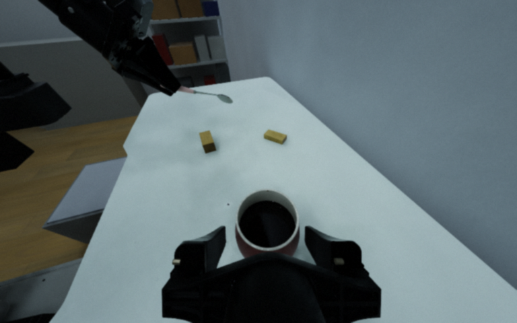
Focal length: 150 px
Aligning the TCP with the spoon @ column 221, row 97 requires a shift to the left.
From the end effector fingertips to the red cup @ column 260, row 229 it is 0.6 inches.
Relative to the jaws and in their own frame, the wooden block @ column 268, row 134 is 0.7 inches to the right, 6.2 inches up and 9.0 inches forward.
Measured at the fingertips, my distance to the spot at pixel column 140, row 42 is 12.5 inches.
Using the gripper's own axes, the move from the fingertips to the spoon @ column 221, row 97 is 3.7 inches to the left, 9.2 inches up and 6.5 inches forward.
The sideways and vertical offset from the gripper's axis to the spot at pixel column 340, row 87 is 7.9 inches to the right and 10.8 inches up.
